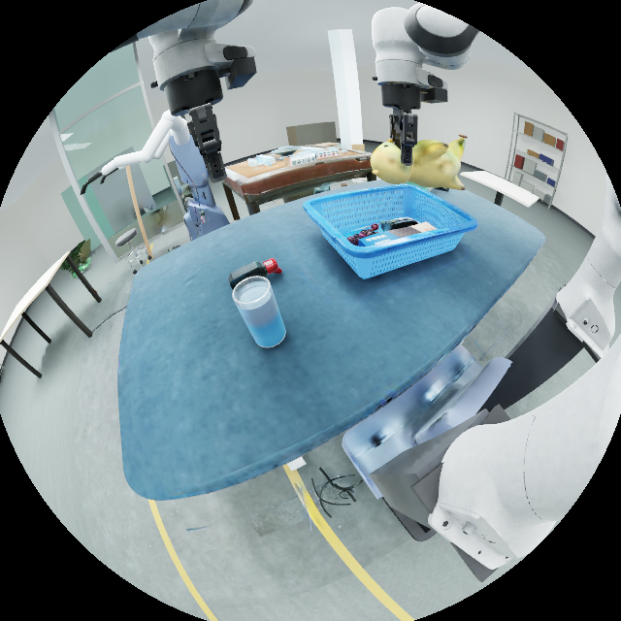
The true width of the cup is 2 inches.
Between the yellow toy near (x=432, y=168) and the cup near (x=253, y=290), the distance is 16 inches.
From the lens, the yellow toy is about 13 inches away.
